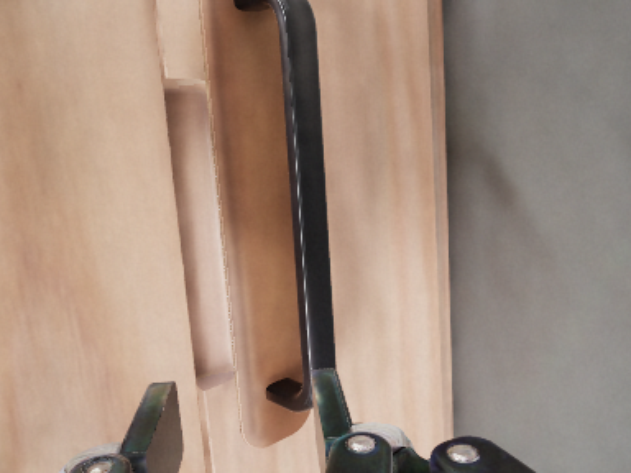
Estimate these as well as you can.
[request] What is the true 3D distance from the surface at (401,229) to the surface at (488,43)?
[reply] The vector from the surface at (401,229) to the surface at (488,43) has a length of 10.2 cm.
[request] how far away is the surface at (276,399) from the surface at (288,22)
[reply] Going straight from the surface at (288,22) to the surface at (276,399) covers 14.9 cm.
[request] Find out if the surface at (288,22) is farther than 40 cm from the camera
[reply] Nope.
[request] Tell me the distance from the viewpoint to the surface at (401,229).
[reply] The surface at (401,229) sits 30.0 cm from the camera.
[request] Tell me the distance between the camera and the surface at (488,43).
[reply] The surface at (488,43) sits 29.4 cm from the camera.
